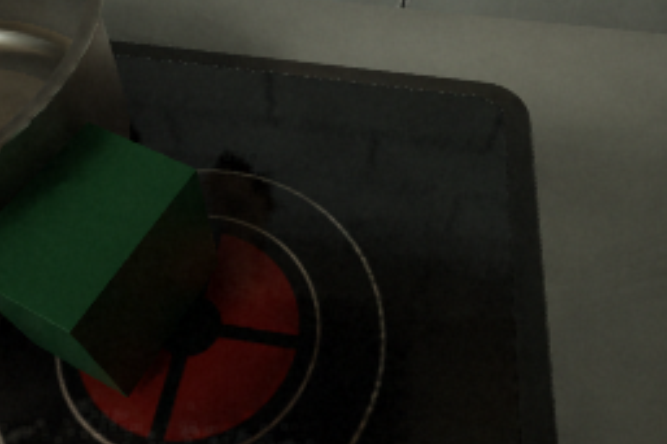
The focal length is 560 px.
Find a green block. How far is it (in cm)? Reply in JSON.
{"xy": [125, 271], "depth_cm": 9.9}
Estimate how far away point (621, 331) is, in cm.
13.4
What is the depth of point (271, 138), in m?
0.162
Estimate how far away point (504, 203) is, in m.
0.150
